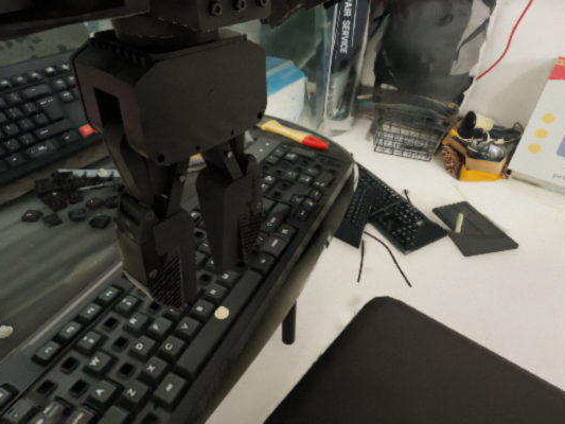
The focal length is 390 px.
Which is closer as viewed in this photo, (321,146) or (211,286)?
(211,286)

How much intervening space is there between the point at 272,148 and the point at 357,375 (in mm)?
309

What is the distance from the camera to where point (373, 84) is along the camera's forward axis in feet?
4.591

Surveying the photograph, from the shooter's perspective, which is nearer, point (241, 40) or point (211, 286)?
point (241, 40)

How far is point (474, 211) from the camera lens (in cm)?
114.1

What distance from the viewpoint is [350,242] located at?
1.023 meters

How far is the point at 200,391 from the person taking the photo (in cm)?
26.6

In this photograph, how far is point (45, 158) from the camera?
527 mm

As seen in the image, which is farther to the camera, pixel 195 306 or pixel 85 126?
pixel 85 126

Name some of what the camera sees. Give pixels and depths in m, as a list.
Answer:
- banner (341, 59): 1.219 m
- small cardboard box (480, 148): 1.335 m
- black keyboard (387, 214): 1.127 m
- paint brush (305, 138): 0.583 m

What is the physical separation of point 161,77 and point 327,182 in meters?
0.318

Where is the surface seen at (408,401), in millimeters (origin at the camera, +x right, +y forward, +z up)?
(144, 444, -216)

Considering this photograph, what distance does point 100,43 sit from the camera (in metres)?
0.185

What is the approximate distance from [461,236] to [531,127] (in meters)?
0.429

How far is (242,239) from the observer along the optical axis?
29.0cm

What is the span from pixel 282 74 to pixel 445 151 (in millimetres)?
641

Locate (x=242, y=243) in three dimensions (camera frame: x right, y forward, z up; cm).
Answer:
(-2.9, 29.2, -2.3)

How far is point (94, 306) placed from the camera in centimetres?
31.6
